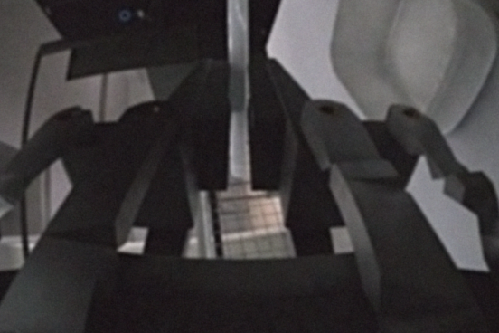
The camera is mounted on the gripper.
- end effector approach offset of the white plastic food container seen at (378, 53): 13.2 centimetres
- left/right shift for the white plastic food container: right 13.9 centimetres
